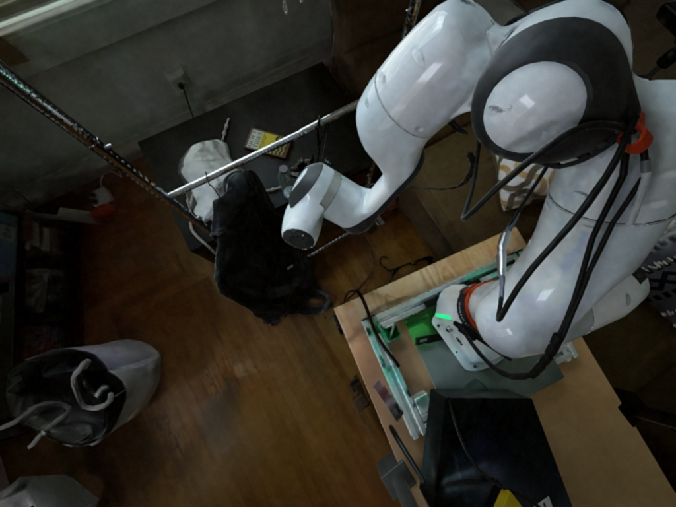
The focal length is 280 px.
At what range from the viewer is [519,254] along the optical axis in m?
0.82

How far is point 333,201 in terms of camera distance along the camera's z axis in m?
0.55

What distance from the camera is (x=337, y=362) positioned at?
1.45 meters

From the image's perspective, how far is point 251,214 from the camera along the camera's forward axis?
100.2 centimetres

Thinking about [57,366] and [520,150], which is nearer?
[520,150]

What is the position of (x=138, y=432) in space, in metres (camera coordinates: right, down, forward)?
(-0.957, 0.859, 1.347)

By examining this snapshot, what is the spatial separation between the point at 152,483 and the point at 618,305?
1833mm

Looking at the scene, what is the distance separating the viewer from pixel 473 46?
0.27 metres

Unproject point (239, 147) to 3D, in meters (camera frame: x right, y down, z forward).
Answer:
(-0.425, -0.459, 1.219)

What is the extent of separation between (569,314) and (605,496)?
79.6 cm

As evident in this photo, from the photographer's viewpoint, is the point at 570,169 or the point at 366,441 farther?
the point at 366,441

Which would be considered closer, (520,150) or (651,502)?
(520,150)

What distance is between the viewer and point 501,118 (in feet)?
0.76

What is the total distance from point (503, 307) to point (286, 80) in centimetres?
141.1

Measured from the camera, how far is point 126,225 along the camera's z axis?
1.59 m

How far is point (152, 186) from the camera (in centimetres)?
64.3

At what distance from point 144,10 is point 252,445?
191.3 cm
